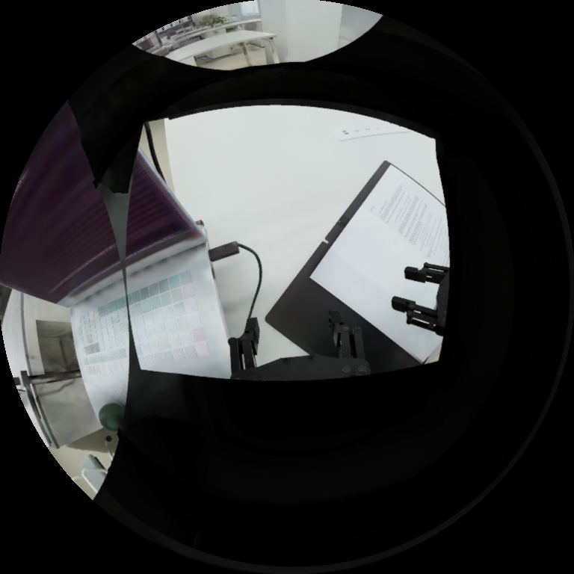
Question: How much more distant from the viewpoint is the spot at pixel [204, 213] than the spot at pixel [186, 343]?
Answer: 17.5 centimetres

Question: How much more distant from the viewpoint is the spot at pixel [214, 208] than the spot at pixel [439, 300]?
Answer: 21.9 centimetres

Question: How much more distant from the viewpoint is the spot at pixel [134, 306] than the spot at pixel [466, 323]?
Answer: 21.4 centimetres

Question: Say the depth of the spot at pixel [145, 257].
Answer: 20.9 centimetres

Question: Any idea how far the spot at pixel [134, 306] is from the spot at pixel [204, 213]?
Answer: 25.8 centimetres

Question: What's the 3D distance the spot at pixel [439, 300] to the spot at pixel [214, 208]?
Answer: 43.7 centimetres

